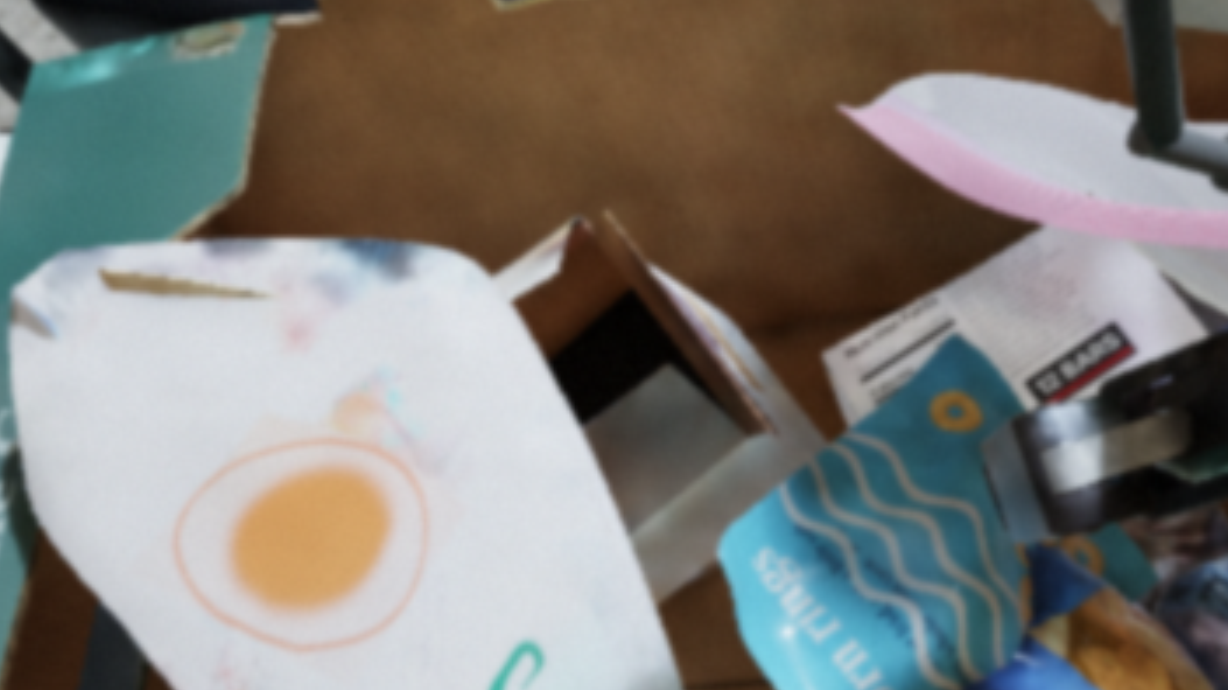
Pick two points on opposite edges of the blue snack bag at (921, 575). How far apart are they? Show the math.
Real span ~ 10.7 cm
Edge pixels: (817, 455), (1000, 667)
Apparent span = sqrt((1000 - 817)**2 + (667 - 455)**2) = 280 px
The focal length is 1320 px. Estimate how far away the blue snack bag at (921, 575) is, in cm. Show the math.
Distance = focal length * real span / apparent span = 1320 * 10.7 / 280 = 50.4 cm
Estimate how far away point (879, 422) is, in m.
0.536
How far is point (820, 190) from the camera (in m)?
0.600
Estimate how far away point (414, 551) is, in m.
0.355
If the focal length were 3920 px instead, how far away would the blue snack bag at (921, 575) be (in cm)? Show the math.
Distance = focal length * real span / apparent span = 3920 * 10.7 / 280 = 149.8 cm
